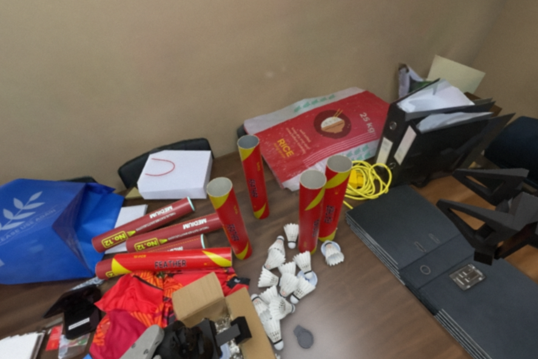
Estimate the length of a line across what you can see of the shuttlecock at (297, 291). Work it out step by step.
Physical size ≈ 7.5 cm
Endpoints: (290, 300), (307, 280)
Apparent size = √((307 - 290)² + (300 - 280)²) = 26 px
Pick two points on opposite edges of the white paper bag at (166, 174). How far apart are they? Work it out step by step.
Physical size ≈ 28.1 cm
Endpoints: (140, 174), (210, 174)
Apparent size = 210 - 140 = 70 px
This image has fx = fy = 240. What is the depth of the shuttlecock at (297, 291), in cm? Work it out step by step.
Depth = focal length · physical size / apparent size = 240 · 7.5 / 26 = 69.2 cm
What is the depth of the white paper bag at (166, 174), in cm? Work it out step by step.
Depth = focal length · physical size / apparent size = 240 · 28.1 / 70 = 96.3 cm
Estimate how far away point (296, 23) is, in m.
1.133
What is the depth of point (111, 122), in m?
1.111
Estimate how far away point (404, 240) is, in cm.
75.3
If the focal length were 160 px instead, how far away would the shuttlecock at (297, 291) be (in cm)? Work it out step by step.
Depth = focal length · physical size / apparent size = 160 · 7.5 / 26 = 46.2 cm
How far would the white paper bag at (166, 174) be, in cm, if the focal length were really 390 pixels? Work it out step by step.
Depth = focal length · physical size / apparent size = 390 · 28.1 / 70 = 156.6 cm
